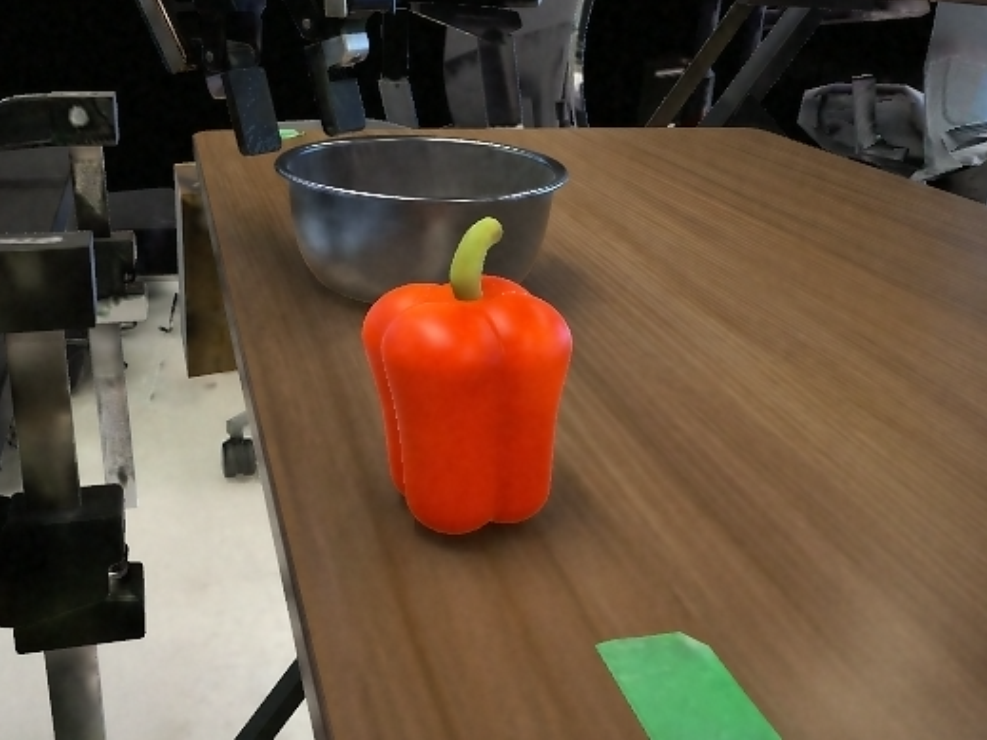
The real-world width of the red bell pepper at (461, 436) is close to 4.8 centimetres.
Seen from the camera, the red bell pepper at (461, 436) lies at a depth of 22.7 centimetres.
